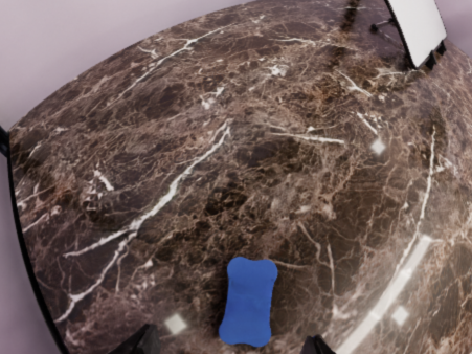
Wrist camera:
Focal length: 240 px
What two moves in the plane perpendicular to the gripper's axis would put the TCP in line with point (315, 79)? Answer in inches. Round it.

right by 4 in / up by 5 in

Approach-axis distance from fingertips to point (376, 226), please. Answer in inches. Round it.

5 in

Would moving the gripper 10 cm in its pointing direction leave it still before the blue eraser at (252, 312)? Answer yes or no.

no

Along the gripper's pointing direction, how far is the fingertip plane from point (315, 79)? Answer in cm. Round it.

28 cm

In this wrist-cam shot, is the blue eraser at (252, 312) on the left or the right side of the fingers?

right

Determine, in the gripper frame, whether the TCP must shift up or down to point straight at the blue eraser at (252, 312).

down

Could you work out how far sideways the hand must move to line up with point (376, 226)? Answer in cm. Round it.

right by 13 cm

